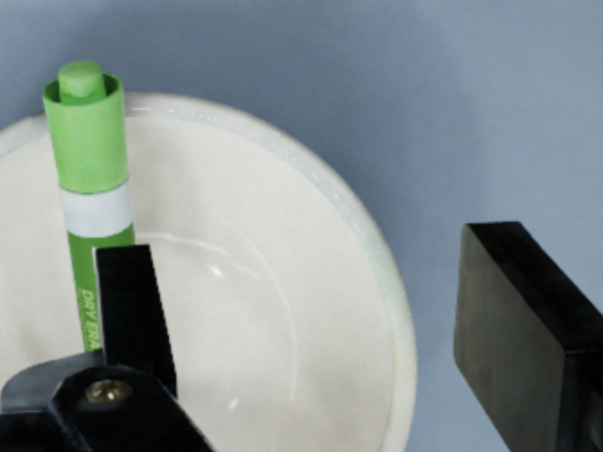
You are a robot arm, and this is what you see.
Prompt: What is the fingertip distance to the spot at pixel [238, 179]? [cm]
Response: 15.4 cm

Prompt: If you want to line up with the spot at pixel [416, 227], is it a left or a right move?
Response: right

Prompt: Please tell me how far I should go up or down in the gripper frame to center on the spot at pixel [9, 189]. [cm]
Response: down 3.9 cm

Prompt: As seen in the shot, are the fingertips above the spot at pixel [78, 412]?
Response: yes

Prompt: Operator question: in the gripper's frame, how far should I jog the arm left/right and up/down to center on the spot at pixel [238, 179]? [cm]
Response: right 1.4 cm, down 3.8 cm

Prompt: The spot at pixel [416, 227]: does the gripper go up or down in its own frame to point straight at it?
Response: down

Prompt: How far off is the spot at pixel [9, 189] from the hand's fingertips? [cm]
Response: 15.9 cm

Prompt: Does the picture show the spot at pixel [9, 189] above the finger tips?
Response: yes

